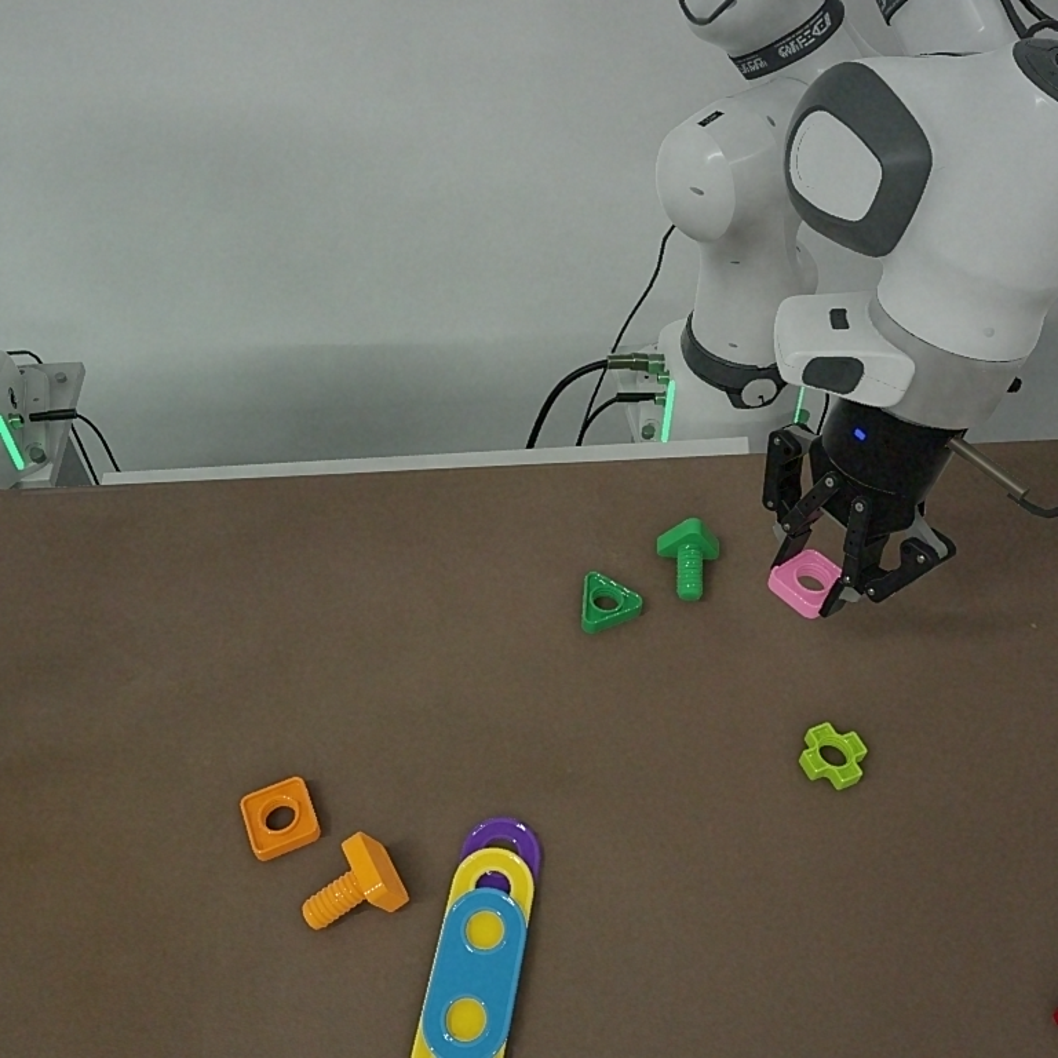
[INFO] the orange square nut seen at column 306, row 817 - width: 0.04 meters
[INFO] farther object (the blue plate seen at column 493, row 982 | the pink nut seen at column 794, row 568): the pink nut
